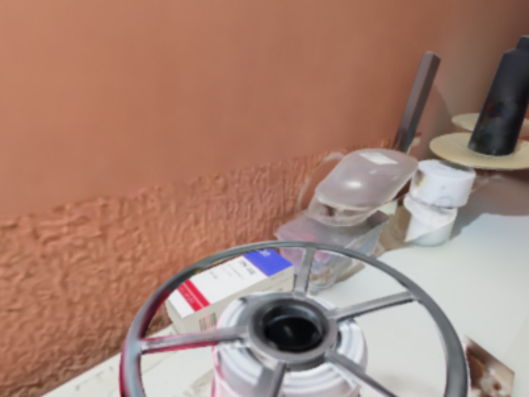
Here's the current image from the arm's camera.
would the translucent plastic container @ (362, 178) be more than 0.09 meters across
no

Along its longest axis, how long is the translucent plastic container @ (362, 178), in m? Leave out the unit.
0.094

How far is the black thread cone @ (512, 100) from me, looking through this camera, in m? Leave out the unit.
0.341

